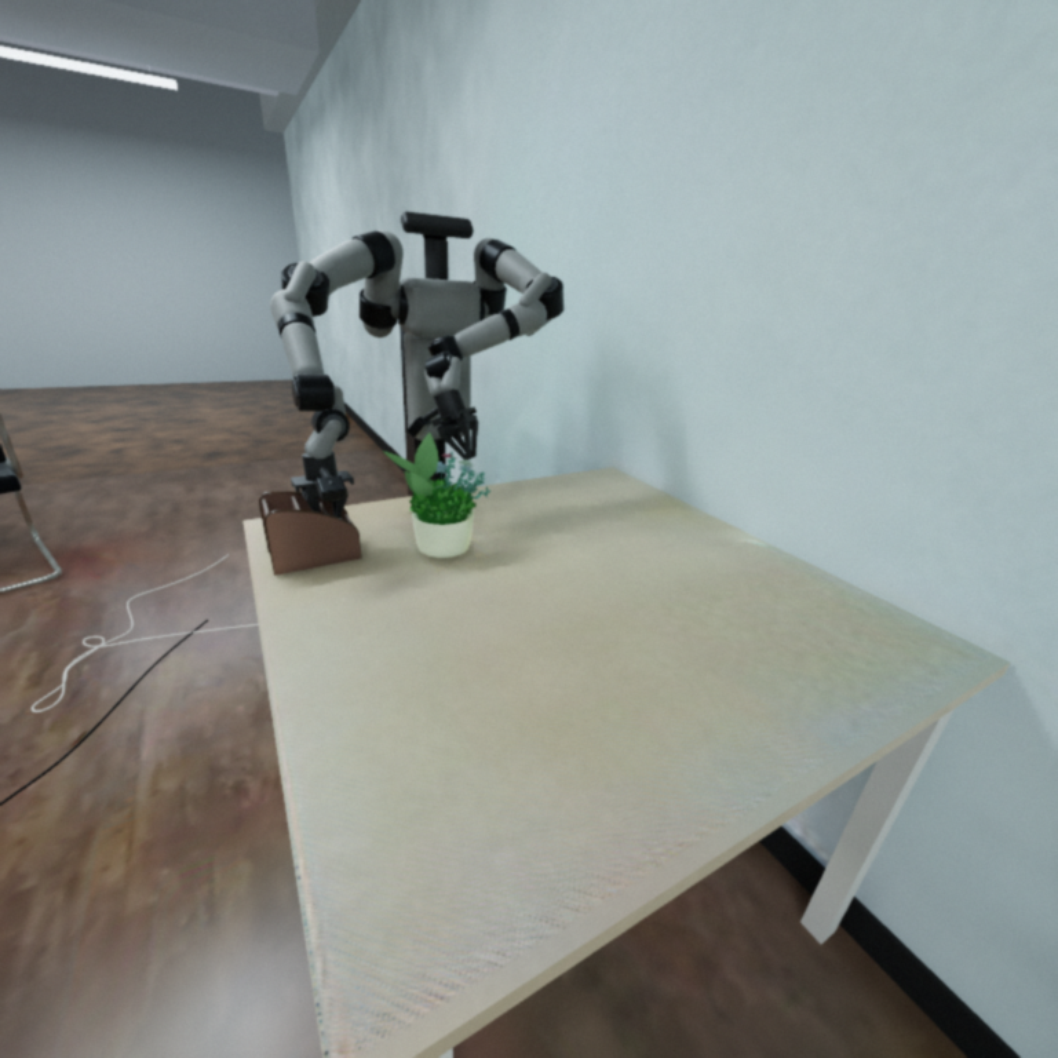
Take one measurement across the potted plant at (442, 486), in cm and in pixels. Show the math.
Real size ~ 23.5 cm
Edge pixels: (425, 438), (466, 550)
Size in pixels = sqrt((466 - 425)**2 + (550 - 438)**2) = 119 px
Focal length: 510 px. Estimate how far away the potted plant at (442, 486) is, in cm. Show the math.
Distance = focal length * real size / size in pixels = 510 * 23.5 / 119 = 100.7 cm
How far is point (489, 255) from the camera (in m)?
1.300
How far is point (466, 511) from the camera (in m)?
0.995
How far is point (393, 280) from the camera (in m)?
1.232
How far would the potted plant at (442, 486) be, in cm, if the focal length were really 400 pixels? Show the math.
Distance = focal length * real size / size in pixels = 400 * 23.5 / 119 = 79.0 cm
